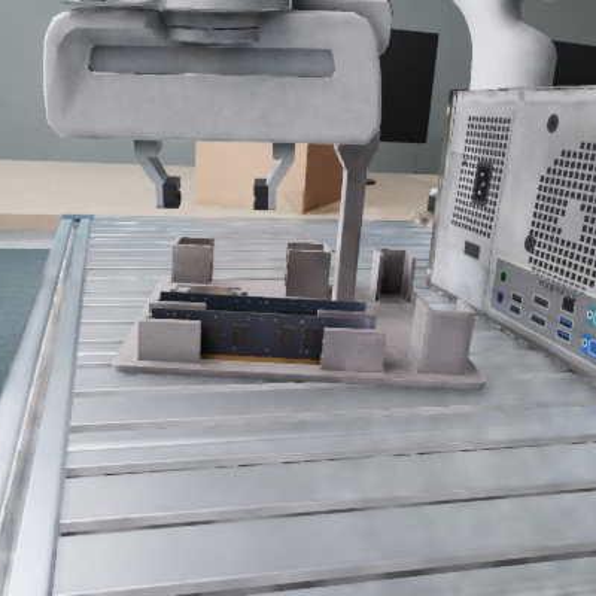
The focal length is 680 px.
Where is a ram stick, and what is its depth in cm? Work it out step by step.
Location: (294, 334)
Edges: (261, 362), (264, 312)
Span in the image = sqrt((264 - 261)^2 + (362 - 312)^2) = 50 px
Actual span: about 3.0 cm
Depth = focal length * actual span / span in the image = 680 * 3.0 / 50 = 40.8 cm
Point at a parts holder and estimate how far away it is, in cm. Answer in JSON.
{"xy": [425, 358], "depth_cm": 39.8}
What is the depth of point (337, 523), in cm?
26.1
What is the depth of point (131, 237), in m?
0.77
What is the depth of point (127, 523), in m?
0.26
